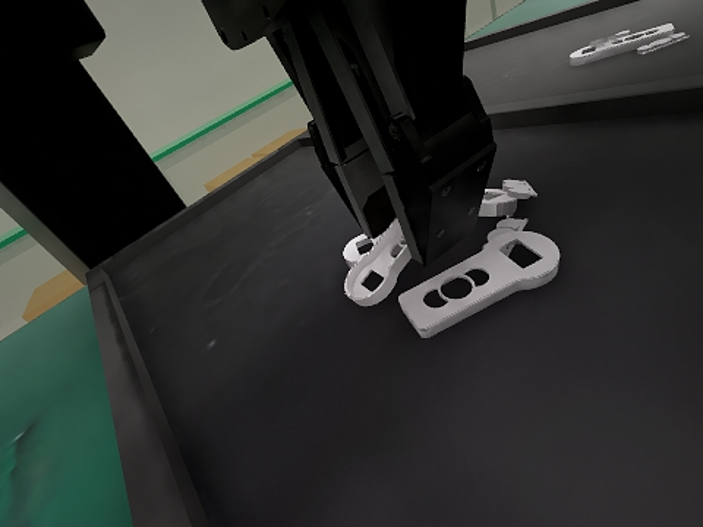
Give me the depth of the white perforated slab at (633, 41). (in mm)
about 250 millimeters
Pixel (646, 508) closer than pixel (51, 75)? (yes/no)
yes
Need depth of pixel (296, 53) from the camera. (in mm)
about 108 millimeters
